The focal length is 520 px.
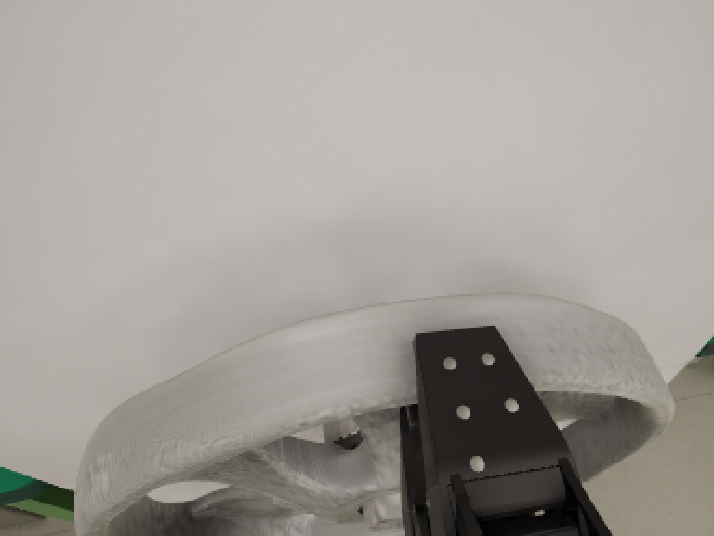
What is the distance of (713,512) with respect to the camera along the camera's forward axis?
1.095 m

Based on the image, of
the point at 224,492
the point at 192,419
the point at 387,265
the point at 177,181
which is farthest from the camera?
the point at 224,492

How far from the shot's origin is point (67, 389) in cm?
34.9

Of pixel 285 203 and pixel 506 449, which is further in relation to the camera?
pixel 285 203

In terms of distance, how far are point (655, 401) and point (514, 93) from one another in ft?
0.443

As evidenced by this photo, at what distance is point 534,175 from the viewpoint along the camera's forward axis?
0.796 feet

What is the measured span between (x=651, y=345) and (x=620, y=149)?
0.892 feet

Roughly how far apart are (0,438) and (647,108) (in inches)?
18.36

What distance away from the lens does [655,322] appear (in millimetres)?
401

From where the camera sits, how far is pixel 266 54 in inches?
6.92

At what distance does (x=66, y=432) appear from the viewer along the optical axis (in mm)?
405

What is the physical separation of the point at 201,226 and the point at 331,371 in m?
0.114

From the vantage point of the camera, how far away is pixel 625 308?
372mm

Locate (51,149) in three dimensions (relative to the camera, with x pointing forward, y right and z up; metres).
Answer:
(0.196, -0.111, 0.043)

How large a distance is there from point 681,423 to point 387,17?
1376 millimetres

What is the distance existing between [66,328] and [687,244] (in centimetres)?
36.8

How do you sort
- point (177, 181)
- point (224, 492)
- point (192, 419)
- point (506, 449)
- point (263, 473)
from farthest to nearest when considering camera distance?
point (224, 492) > point (263, 473) > point (177, 181) > point (192, 419) > point (506, 449)

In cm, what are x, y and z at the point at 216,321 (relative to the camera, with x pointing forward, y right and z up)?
(30.7, -8.1, -3.1)

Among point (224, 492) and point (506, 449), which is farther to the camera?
point (224, 492)

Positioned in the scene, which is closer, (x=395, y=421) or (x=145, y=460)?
(x=145, y=460)

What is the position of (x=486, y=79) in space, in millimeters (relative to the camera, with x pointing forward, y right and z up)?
(195, 49, 72)

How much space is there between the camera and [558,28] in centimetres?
18.1

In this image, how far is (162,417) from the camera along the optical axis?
0.173 meters
